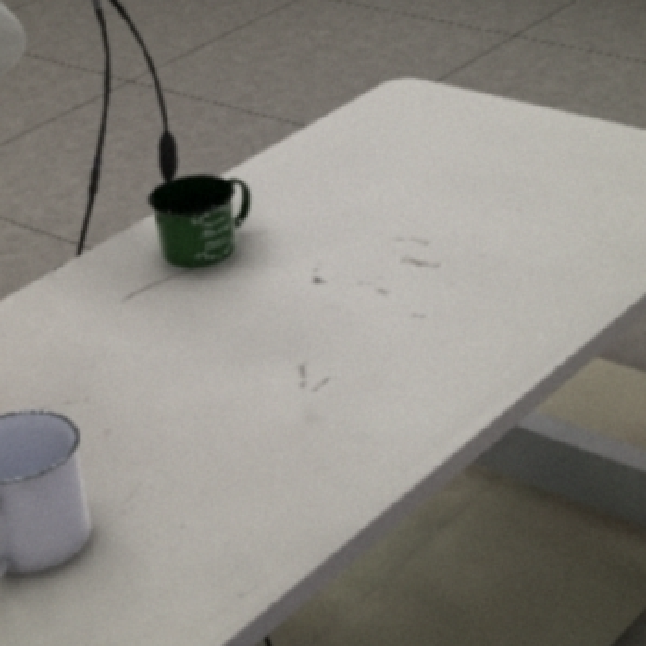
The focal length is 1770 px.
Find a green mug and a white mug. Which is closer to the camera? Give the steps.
Green mug: pixel (197, 237), depth ≈ 196.2 cm
White mug: pixel (34, 517), depth ≈ 149.2 cm
Comparison: 149.2 < 196.2
Answer: white mug
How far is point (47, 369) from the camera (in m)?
1.818
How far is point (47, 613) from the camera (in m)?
1.468
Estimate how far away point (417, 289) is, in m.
1.900
